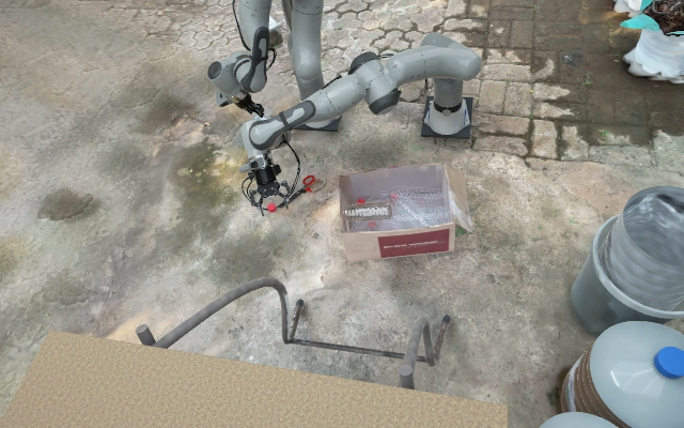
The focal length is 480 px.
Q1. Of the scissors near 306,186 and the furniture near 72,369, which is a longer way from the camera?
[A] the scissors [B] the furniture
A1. A

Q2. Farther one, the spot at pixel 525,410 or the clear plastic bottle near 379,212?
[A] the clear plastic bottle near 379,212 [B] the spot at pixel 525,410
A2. A

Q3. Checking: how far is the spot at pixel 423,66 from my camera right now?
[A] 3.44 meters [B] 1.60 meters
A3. B

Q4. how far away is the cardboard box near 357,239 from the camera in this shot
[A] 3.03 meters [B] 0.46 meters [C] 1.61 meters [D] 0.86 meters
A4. C

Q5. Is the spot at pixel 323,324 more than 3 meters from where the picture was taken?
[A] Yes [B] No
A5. B

